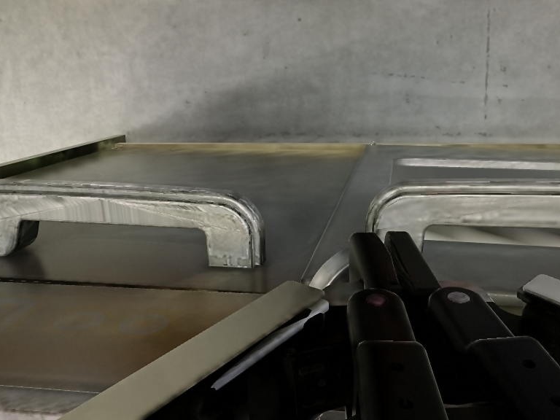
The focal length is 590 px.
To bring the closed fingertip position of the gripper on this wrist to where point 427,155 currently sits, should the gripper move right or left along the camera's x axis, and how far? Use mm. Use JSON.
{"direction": "right", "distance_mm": 116}

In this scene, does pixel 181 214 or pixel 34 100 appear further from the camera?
pixel 34 100

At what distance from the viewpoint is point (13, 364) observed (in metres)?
0.192

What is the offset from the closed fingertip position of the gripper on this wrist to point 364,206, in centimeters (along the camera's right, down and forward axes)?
(2.4, -1.7, 19.3)

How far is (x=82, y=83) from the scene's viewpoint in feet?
2.428

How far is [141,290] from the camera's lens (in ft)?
0.826

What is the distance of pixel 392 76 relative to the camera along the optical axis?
2.174 ft

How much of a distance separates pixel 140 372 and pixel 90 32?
2.308ft

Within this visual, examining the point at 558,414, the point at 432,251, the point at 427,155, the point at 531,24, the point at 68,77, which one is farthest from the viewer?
the point at 68,77

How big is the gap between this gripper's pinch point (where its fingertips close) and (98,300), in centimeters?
12.8

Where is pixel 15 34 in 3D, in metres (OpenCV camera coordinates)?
(-0.329, -0.218, 0.742)

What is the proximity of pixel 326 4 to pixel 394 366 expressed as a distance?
2.032 ft

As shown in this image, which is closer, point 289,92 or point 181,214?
point 181,214

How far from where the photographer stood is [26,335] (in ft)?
0.698

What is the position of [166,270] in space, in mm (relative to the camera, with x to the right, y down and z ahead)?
(-54, 29, 282)

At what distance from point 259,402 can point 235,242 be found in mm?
166

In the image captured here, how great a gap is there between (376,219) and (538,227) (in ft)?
0.224

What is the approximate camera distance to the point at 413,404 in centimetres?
8.6

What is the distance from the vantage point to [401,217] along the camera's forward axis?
257mm

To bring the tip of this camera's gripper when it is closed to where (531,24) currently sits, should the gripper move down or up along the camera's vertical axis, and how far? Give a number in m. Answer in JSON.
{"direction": "up", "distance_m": 0.214}

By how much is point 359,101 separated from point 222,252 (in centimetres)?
44.0

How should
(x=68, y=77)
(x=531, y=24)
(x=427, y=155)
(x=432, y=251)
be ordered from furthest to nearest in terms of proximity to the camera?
1. (x=68, y=77)
2. (x=531, y=24)
3. (x=427, y=155)
4. (x=432, y=251)

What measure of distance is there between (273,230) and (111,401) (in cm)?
25.9

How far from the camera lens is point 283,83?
68.9 cm

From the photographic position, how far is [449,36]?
640mm

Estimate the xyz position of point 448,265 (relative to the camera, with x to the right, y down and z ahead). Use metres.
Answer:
(0.074, 0.024, 0.255)

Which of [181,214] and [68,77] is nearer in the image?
[181,214]
